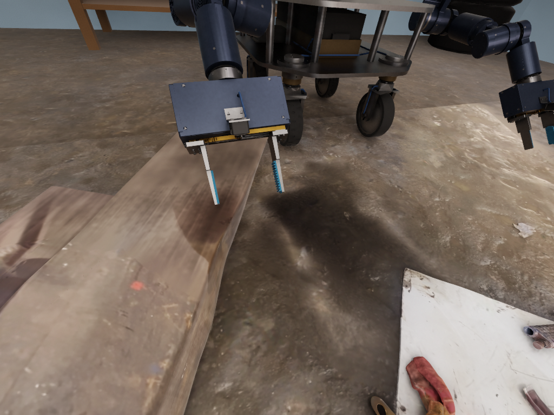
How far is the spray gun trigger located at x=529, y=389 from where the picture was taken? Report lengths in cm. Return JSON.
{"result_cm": 35.1}
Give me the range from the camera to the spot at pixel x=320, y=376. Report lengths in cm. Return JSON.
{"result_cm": 35.7}
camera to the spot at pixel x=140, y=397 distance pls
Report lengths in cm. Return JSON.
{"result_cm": 20.7}
